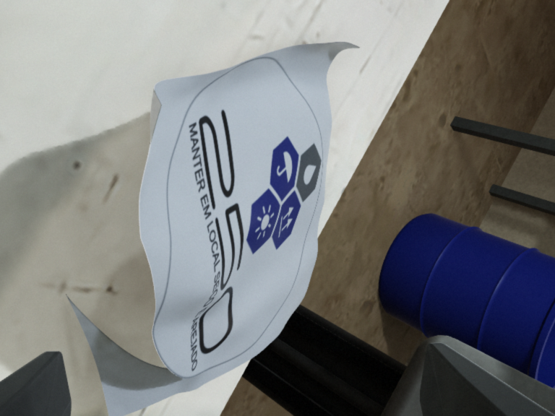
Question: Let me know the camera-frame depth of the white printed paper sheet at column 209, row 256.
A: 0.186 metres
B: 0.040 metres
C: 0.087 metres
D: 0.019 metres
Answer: A

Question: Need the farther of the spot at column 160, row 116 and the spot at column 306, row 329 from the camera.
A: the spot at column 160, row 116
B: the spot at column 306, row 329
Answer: B

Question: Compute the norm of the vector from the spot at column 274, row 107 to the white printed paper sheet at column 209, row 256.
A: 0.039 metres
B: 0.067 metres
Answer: B

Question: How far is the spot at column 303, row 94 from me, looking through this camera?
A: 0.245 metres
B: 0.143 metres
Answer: A

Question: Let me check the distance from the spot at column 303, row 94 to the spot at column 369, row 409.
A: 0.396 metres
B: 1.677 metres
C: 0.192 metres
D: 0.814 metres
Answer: A

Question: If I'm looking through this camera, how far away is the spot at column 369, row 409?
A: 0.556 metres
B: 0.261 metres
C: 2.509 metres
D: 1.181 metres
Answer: A

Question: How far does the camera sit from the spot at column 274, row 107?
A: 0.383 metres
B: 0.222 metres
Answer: B

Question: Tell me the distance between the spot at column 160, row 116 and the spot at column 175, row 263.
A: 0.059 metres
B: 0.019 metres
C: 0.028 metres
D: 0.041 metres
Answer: D

